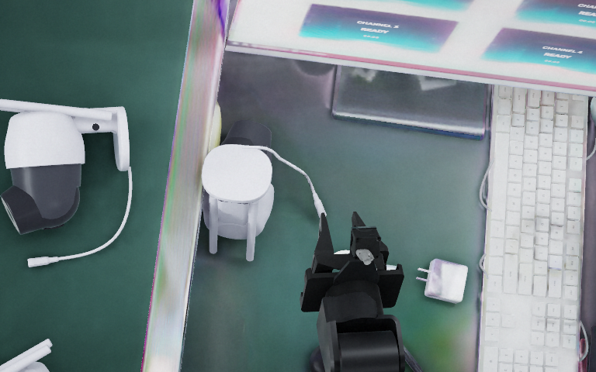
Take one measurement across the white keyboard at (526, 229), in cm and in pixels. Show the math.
Physical size ≈ 12.9 cm
Endpoints: (484, 228), (583, 231)
Size in pixels = sqrt((583 - 484)^2 + (231 - 228)^2) = 99 px
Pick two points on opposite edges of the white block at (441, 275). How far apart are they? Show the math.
Physical size ≈ 4.9 cm
Endpoints: (436, 299), (445, 261)
Size in pixels = sqrt((445 - 436)^2 + (299 - 261)^2) = 39 px
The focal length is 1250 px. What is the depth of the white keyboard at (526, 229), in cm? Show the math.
Depth = focal length * physical size / size in pixels = 1250 * 12.9 / 99 = 162.9 cm
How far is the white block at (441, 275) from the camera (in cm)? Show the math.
Depth = focal length * physical size / size in pixels = 1250 * 4.9 / 39 = 157.1 cm
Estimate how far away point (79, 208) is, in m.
1.415
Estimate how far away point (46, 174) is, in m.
1.341
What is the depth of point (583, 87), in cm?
155.7
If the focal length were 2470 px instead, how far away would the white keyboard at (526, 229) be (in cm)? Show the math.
Depth = focal length * physical size / size in pixels = 2470 * 12.9 / 99 = 321.8 cm
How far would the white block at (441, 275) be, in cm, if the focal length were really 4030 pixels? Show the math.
Depth = focal length * physical size / size in pixels = 4030 * 4.9 / 39 = 506.3 cm
